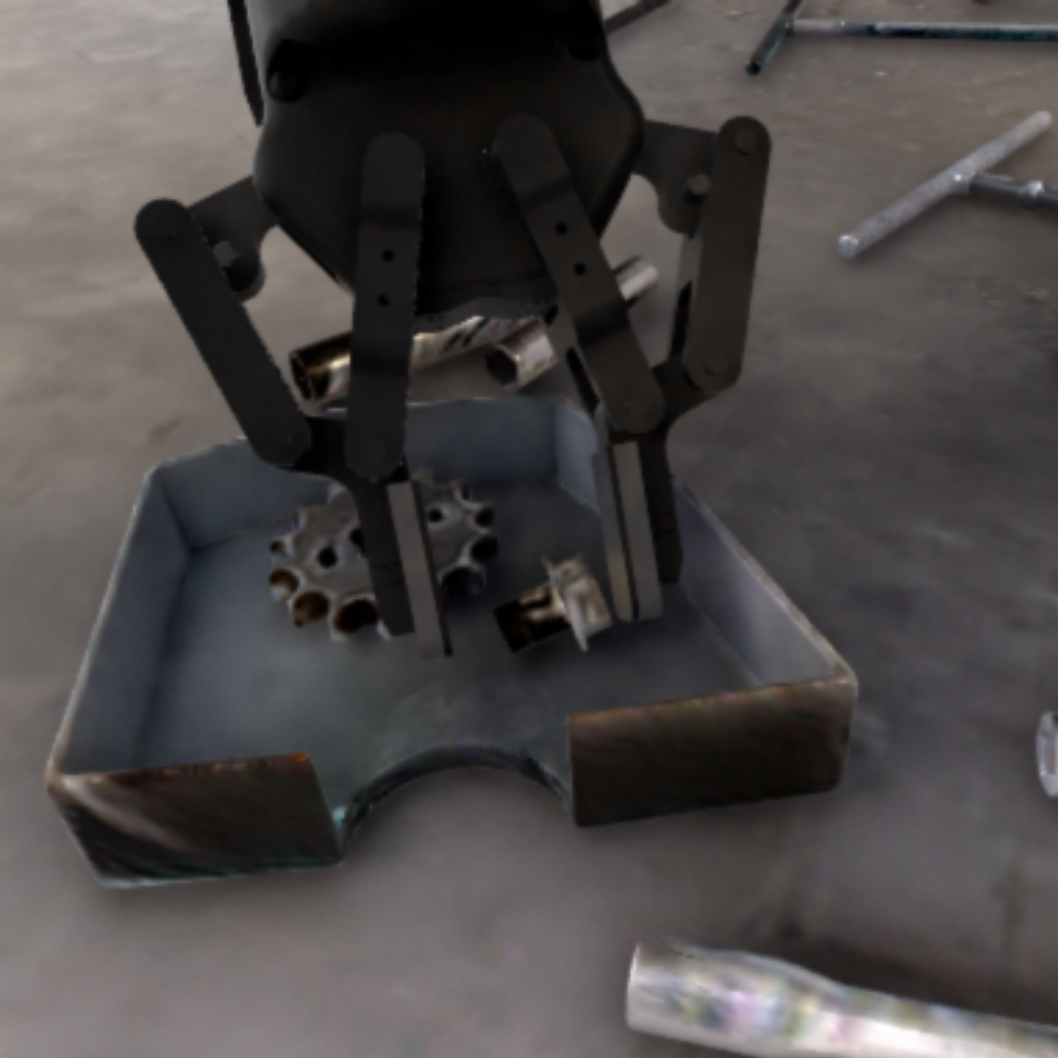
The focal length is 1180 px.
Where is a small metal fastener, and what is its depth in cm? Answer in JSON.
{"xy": [548, 603], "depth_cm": 26.4}
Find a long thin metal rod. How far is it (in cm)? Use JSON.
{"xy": [823, 26], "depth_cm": 63.5}
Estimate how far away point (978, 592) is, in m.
0.291
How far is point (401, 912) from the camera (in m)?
0.231
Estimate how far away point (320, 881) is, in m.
0.238
